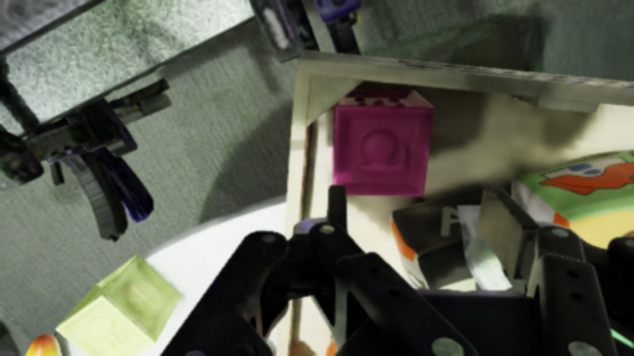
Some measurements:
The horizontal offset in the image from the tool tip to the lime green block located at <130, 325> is 183 millimetres to the left.
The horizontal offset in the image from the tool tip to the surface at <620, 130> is 161 millimetres to the right.
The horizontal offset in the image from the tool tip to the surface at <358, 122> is 21 millimetres to the left.
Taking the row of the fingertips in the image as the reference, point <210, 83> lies above it.
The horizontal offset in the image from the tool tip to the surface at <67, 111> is 203 millimetres to the left.
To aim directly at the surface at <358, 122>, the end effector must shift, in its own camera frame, up.
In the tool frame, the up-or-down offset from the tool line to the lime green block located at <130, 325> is 135 millimetres down.
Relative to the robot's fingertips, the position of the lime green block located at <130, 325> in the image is lower.
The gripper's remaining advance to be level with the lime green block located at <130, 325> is 58 millimetres.
